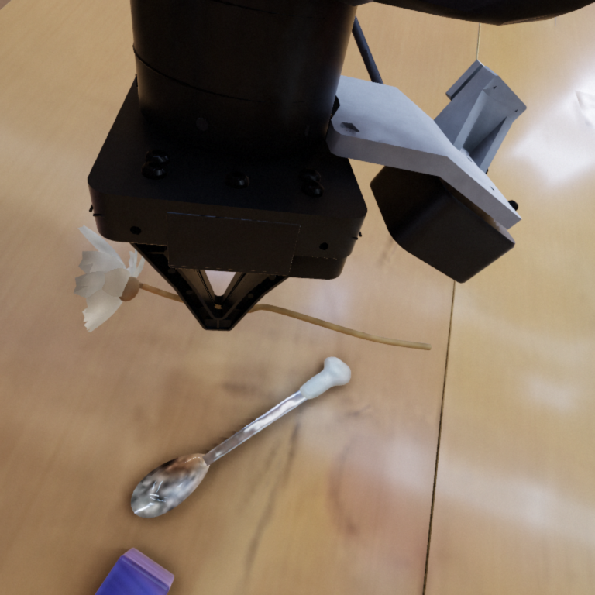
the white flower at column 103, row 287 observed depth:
15.7cm.
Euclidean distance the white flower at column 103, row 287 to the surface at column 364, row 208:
11.1cm.
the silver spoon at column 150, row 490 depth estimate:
21.7cm.
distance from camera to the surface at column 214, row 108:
9.6cm.
